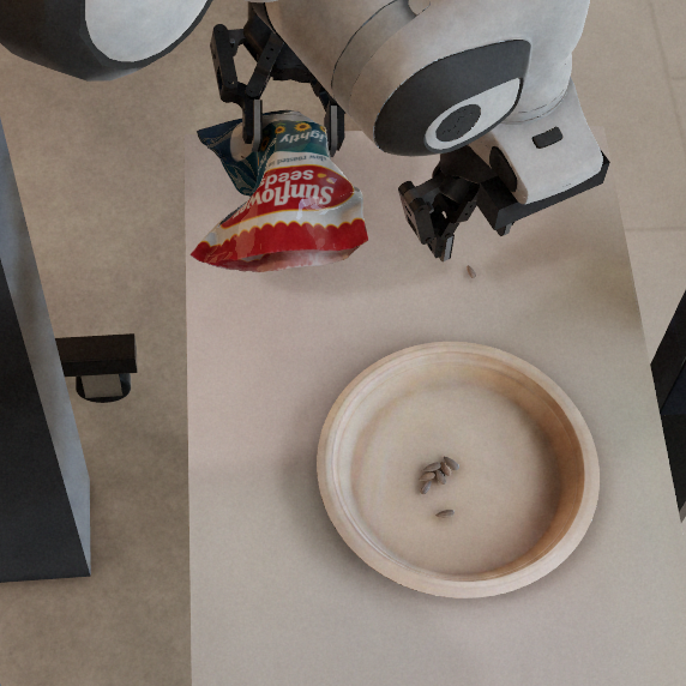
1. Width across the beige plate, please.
About 0.220 m
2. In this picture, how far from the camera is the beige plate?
About 1.152 m
